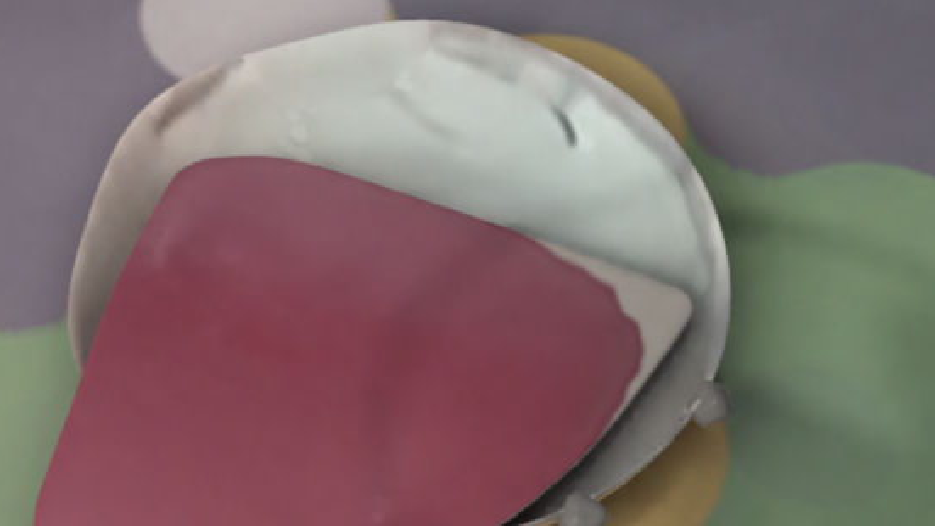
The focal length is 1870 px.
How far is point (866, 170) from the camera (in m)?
0.478
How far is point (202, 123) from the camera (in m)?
0.475
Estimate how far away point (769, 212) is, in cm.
46.9
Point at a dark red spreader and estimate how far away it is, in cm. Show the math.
Location: (238, 384)
Edges: (93, 340), (536, 498)
Span in the image = √((536 - 93)² + (498 - 340)²) = 470 px
Actual span ≈ 10.3 cm
Depth = focal length × actual span / span in the image = 1870 × 10.3 / 470 = 41.0 cm
